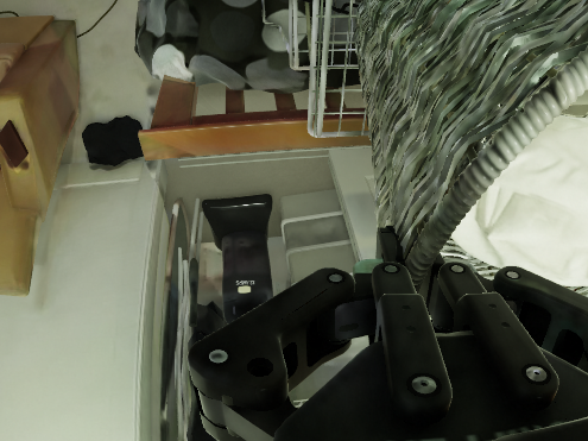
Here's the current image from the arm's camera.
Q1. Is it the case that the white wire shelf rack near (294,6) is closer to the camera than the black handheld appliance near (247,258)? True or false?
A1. true

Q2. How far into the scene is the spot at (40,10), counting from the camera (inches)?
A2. I'd estimate 44.8 inches.

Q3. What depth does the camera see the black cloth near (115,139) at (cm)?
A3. Roughly 162.7 centimetres from the viewpoint.

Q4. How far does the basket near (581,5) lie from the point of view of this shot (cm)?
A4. Estimated at 8.6 centimetres.

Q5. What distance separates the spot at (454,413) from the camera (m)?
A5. Roughly 0.067 metres from the viewpoint.

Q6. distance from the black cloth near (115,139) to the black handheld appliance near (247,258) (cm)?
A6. 90.5 centimetres

